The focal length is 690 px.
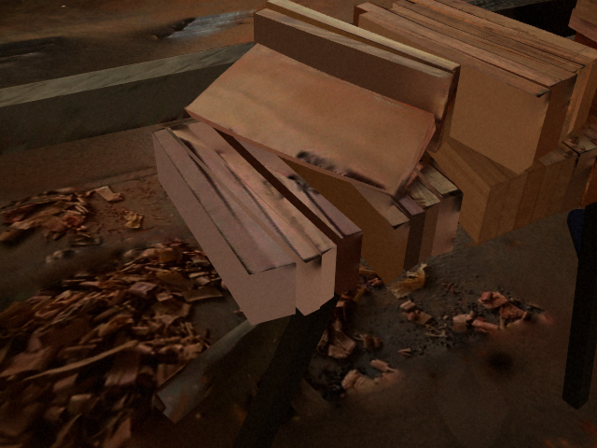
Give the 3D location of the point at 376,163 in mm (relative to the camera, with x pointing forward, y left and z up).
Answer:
(607, -69, 53)

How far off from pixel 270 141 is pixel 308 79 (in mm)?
81

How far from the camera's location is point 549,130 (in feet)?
2.094

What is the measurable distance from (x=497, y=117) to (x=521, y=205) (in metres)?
0.094

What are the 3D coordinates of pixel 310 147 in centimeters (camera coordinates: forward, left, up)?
(63.2, -1.1, 7.0)

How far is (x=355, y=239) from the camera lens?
1.887 ft

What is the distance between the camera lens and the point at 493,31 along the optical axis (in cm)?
70.4

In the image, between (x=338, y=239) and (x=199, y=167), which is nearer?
(x=338, y=239)

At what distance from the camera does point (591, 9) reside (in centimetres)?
79.7

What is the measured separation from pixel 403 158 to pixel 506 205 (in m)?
0.121

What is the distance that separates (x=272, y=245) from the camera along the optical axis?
1.862 feet

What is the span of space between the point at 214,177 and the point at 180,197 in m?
0.047

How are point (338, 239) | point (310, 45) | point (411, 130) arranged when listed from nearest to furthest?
point (338, 239)
point (411, 130)
point (310, 45)

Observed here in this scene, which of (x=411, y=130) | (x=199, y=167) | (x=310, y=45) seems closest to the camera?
(x=411, y=130)

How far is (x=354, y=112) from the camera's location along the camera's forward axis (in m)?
0.641

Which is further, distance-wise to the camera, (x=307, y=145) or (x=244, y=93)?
(x=244, y=93)

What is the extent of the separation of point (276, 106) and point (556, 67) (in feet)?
0.869

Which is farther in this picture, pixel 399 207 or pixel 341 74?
pixel 341 74

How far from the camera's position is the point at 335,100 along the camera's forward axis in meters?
0.655

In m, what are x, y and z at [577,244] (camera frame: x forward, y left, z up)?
(1.332, -0.548, -0.039)

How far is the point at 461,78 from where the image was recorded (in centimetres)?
64.6

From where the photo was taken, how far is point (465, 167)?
655 mm

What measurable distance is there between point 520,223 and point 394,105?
17.8 centimetres
